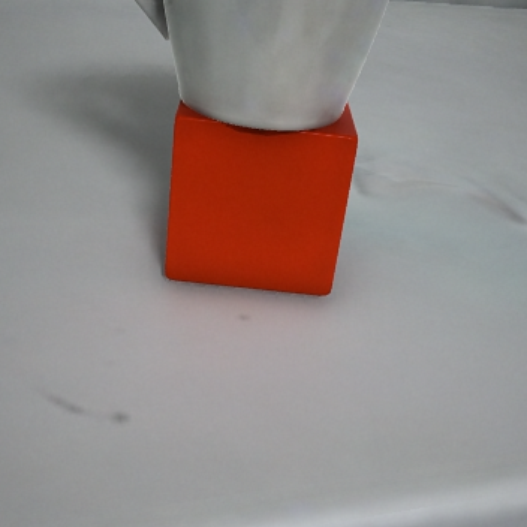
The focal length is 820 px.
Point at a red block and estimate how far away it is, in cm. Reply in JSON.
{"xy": [265, 213], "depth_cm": 22.9}
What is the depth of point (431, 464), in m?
0.183
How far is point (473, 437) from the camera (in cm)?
19.3
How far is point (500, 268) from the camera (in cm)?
27.6
